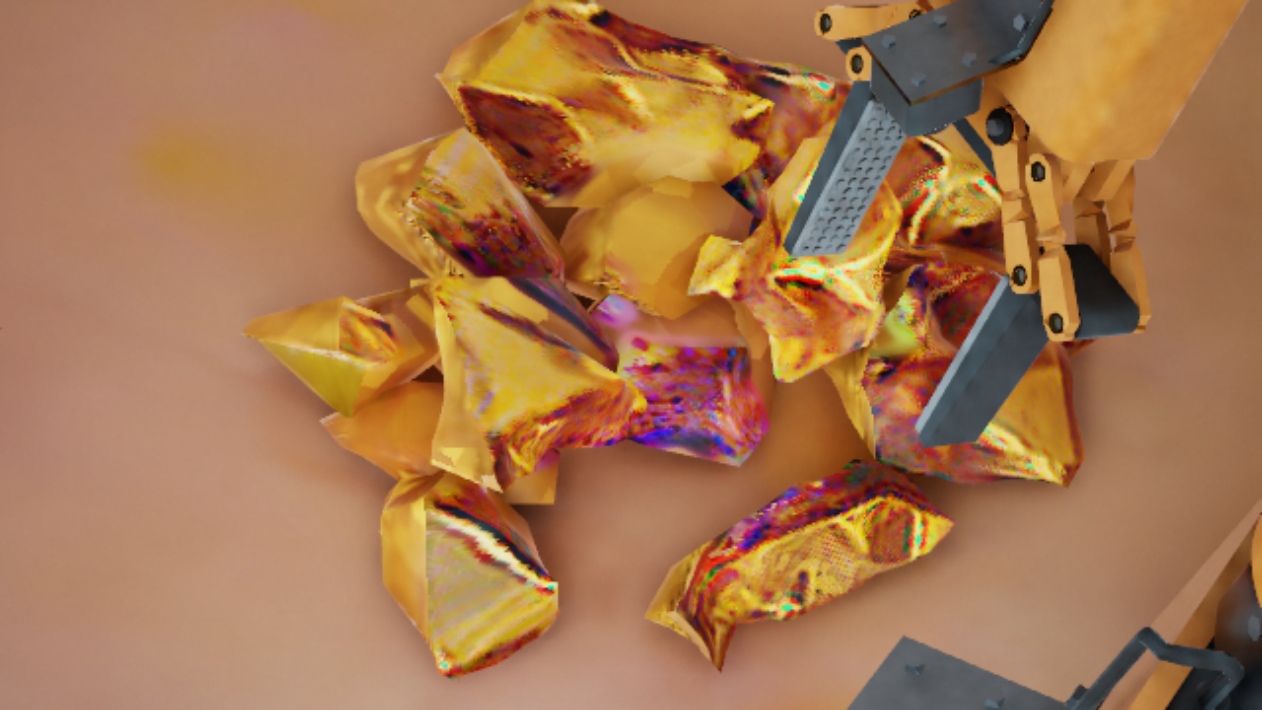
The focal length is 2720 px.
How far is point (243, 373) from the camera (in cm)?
95.1
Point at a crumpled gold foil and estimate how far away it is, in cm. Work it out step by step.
Location: (831, 533)
Opposite edges: (670, 628), (916, 487)
Apparent size = √((916 − 670)² + (628 − 487)²) = 284 px
True size ≈ 9.7 cm
Distance = focal length × true size / apparent size = 2720 × 9.7 / 284 = 92.9 cm
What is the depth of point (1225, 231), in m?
1.01
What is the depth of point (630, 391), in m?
0.89
